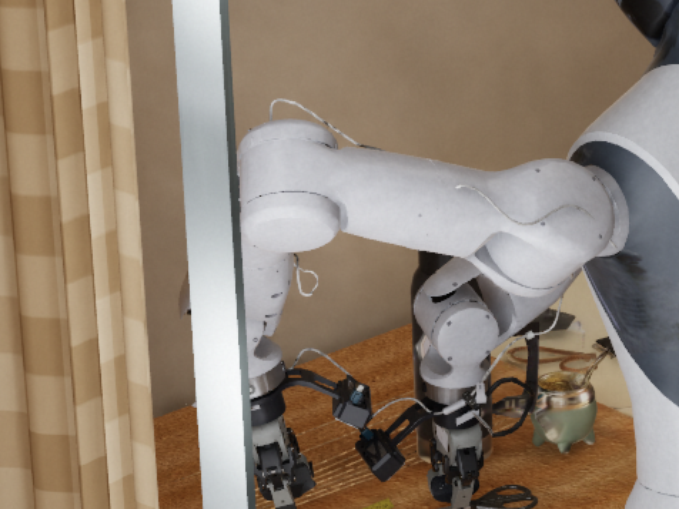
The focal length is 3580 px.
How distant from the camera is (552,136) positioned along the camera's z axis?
4.990m

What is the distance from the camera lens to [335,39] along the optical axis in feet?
15.355

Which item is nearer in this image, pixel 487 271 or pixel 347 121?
pixel 487 271

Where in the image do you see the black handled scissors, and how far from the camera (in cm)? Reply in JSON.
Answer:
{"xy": [488, 502], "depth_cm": 424.0}

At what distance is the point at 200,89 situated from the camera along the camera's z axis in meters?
3.227

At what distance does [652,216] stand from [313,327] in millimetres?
1144

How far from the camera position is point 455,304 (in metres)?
4.072

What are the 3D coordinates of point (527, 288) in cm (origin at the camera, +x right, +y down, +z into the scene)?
(19.4, 3.5, 370.7)

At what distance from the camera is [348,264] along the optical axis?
480.0 centimetres

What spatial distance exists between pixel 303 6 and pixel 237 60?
121 millimetres

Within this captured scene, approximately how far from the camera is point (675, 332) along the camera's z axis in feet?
12.383

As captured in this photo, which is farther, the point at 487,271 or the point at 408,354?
the point at 408,354

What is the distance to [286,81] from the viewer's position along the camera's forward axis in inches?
182.80

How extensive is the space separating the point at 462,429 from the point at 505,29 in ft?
2.916

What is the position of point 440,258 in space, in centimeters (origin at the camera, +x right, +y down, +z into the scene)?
(12.1, 0.5, 432.0)

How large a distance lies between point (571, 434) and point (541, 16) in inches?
29.25

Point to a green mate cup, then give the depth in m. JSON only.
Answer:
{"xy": [572, 422], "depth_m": 4.404}

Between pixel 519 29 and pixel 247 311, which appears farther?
pixel 519 29

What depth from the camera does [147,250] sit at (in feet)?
14.977
